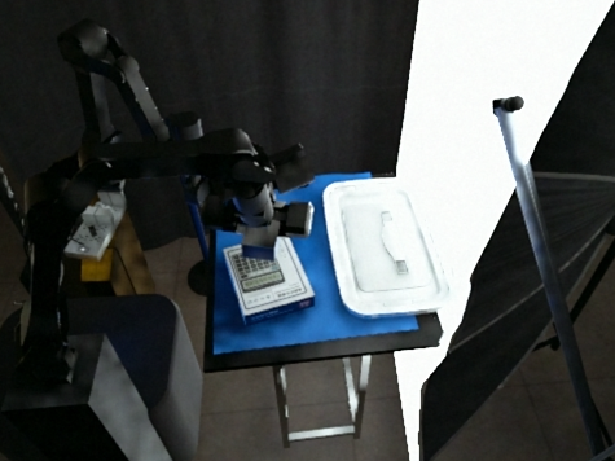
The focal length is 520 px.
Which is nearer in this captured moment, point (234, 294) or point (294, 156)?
point (294, 156)

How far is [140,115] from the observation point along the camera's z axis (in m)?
1.055

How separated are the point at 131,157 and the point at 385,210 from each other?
25.63 inches

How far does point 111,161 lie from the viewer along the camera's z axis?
683 mm

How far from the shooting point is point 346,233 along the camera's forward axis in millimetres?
1150

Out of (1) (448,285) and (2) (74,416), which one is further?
(1) (448,285)

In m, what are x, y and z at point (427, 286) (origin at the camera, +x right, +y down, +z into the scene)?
(0.245, 0.115, 1.044)

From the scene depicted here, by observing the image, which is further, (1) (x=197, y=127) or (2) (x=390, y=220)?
(2) (x=390, y=220)

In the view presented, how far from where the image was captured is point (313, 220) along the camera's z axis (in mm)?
1185

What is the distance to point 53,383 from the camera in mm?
921

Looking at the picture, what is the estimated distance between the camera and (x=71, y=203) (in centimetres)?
67.9

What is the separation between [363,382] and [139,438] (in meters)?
0.540

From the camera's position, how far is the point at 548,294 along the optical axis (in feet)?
2.453

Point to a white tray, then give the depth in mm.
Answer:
(377, 257), 1098 mm

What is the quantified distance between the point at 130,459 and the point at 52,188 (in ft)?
2.141

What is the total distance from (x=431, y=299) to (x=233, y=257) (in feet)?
1.328

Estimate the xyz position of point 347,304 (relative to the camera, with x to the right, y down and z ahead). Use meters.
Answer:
(0.077, 0.143, 0.995)

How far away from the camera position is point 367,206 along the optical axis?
1.207 meters
